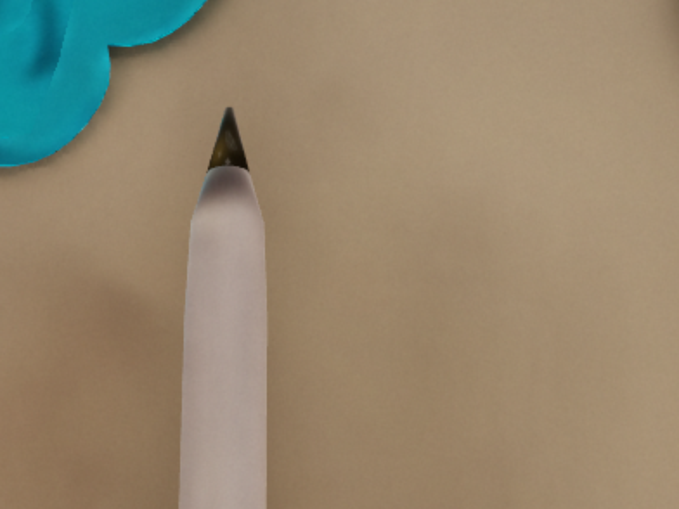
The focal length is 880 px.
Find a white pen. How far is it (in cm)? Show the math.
Location: (239, 502)
Edges: (180, 449), (266, 451)
Size in pixels = √((266 - 180)² + (451 - 449)²) = 86 px
Real size ≈ 1.0 cm
Depth = focal length × real size / size in pixels = 880 × 1.0 / 86 = 10.2 cm
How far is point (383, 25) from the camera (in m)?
0.18
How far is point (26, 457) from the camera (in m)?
0.16
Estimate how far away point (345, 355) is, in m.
0.17
